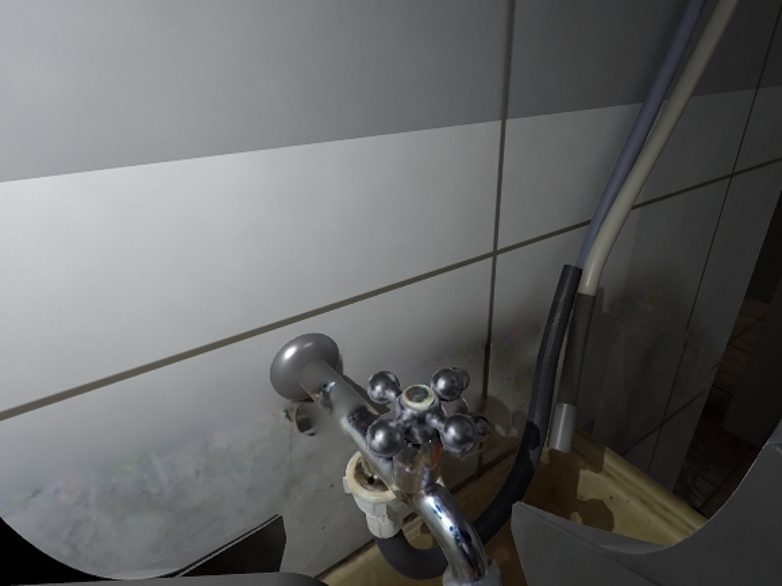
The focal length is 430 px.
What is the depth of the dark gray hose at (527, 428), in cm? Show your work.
Real size ≈ 22.4 cm
Opposite edges: (486, 543), (579, 285)
Size in the image = √((579 − 486)² + (543 − 285)²) = 274 px
Distance = focal length × real size / size in the image = 430 × 22.4 / 274 = 35.2 cm
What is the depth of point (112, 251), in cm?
21.1
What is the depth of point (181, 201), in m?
0.220
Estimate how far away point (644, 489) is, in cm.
46.3
